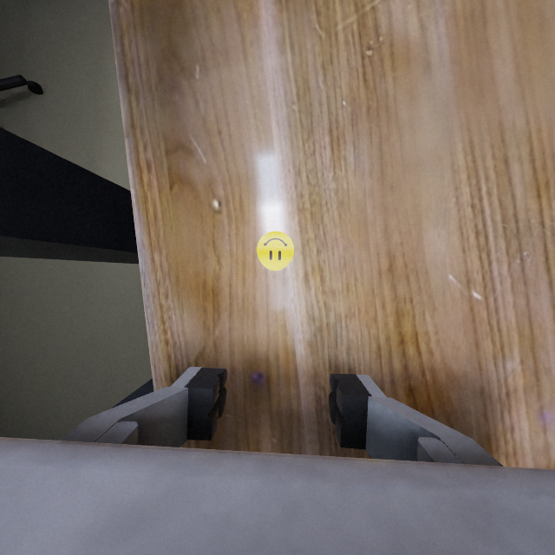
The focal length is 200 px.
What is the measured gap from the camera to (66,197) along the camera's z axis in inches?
12.31

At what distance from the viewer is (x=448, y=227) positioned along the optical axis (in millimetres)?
123

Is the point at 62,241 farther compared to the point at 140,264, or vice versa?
the point at 62,241

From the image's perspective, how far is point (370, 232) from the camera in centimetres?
12.8

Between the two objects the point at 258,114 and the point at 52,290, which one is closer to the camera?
the point at 258,114

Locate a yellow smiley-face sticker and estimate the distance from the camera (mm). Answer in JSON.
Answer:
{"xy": [280, 254], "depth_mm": 133}

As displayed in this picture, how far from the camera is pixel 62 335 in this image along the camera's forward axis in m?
1.146

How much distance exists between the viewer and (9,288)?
117.5 cm

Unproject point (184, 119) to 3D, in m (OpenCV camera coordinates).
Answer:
(-0.066, -0.112, 0.139)

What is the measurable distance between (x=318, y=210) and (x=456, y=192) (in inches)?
3.33

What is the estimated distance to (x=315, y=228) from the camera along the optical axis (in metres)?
0.132

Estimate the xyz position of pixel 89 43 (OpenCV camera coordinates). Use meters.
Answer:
(-1.034, -1.287, 1.086)

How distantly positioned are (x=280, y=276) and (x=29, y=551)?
121 mm

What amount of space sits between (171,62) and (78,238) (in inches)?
12.75

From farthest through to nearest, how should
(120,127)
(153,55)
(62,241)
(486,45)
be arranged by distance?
(120,127), (62,241), (153,55), (486,45)

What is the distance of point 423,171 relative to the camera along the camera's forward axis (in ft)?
0.407

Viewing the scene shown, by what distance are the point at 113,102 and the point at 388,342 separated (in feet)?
5.540

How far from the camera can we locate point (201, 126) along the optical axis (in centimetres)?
13.8
